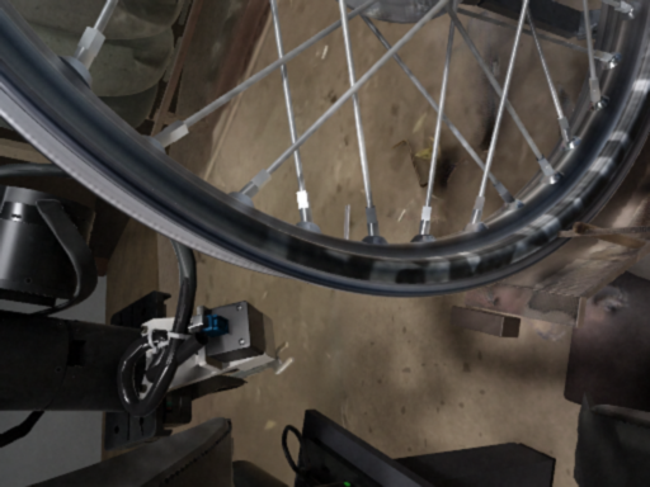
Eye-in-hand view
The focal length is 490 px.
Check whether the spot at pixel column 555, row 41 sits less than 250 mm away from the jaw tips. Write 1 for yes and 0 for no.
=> 0
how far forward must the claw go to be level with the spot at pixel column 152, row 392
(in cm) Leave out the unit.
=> 20.3
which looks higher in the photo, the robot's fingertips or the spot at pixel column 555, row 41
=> the spot at pixel column 555, row 41
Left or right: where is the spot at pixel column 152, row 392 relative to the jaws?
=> left
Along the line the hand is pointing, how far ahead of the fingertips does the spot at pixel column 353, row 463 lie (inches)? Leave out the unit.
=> 13.6
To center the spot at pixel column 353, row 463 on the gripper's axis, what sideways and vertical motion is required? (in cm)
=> right by 1.4 and down by 23.3
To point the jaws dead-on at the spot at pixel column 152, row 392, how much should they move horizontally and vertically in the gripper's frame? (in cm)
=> left by 11.3 and down by 9.2
